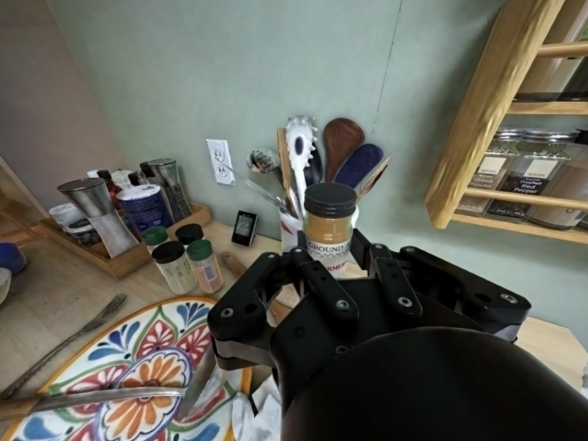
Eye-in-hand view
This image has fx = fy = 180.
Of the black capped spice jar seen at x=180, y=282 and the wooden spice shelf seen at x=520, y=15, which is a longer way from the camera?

the black capped spice jar

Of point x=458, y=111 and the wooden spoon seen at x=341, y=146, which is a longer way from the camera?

the wooden spoon seen at x=341, y=146

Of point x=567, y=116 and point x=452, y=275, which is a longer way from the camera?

point x=567, y=116

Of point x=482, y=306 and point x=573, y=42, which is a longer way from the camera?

point x=573, y=42

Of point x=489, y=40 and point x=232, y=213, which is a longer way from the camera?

point x=232, y=213

